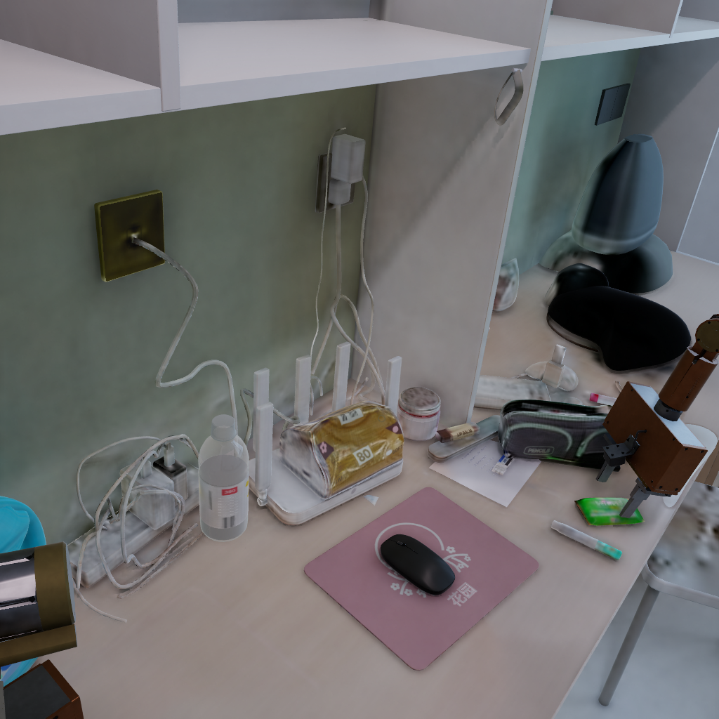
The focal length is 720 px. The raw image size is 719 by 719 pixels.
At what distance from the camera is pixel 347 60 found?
0.72 meters

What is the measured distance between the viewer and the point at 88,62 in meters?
0.56

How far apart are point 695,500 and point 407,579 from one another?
38.71 inches

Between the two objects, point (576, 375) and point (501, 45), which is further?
point (576, 375)

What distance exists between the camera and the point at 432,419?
3.977 ft

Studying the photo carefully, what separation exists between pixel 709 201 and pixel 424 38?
6.211 feet

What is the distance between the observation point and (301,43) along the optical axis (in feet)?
2.59

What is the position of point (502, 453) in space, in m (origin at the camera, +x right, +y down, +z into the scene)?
(0.242, 0.159, 1.222)

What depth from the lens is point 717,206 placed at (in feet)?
8.05

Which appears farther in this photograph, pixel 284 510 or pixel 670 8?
pixel 670 8

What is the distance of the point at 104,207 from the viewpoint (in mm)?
802

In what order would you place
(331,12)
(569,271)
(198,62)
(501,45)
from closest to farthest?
(198,62) < (501,45) < (331,12) < (569,271)

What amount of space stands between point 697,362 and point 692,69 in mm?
1311

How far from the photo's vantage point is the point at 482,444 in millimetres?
1239

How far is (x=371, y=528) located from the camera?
1041 mm

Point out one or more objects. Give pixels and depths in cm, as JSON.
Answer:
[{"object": "white paper", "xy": [484, 459], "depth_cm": 120.3}, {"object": "black wireless mouse", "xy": [403, 557], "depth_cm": 96.8}, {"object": "dark blue tapered block", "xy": [625, 209], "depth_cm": 173.0}]

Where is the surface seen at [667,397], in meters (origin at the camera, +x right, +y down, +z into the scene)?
(0.428, 0.052, 1.002)

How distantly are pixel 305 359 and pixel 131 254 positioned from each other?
32.1cm
